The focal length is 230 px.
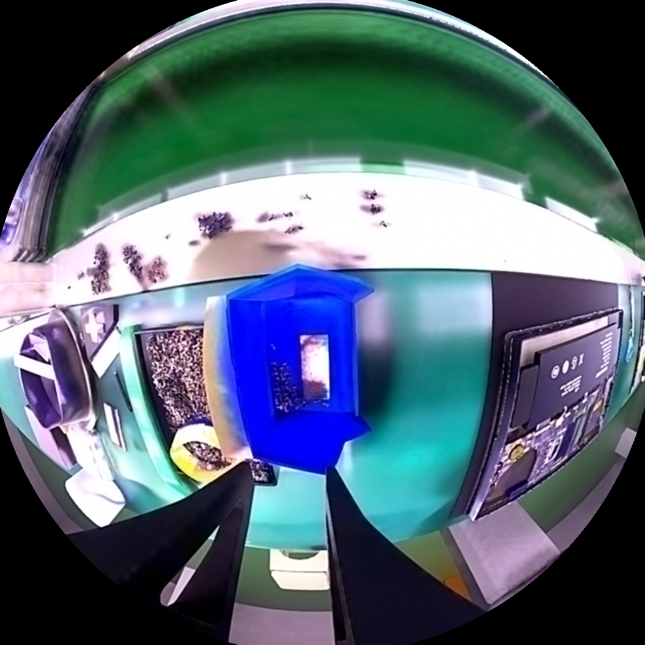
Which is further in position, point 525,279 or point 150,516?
point 525,279

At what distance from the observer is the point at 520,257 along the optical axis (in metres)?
0.147

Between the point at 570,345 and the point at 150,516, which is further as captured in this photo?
the point at 570,345

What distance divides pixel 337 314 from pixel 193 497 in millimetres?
136

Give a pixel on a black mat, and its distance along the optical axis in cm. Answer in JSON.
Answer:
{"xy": [540, 294], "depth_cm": 15.8}

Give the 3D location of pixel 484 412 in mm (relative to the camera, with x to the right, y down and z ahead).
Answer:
(155, 86, 169)

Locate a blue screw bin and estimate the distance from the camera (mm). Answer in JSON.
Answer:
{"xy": [236, 325], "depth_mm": 113}

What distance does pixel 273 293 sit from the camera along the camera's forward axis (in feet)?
0.425

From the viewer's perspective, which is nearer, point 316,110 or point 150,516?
point 150,516

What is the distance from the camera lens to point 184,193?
16.6cm

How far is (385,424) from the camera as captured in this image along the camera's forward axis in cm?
17.1

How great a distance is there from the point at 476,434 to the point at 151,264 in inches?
13.18

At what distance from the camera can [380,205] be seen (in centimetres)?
14.4

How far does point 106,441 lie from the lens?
17.8 cm

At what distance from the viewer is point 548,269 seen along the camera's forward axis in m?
0.148

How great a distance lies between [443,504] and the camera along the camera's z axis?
18.6 cm

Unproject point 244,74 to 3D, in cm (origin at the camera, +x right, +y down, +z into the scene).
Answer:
(-9.5, -29.9, 14.7)

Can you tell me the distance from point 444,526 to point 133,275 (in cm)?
45.8

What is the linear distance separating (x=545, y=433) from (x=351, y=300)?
0.291 meters
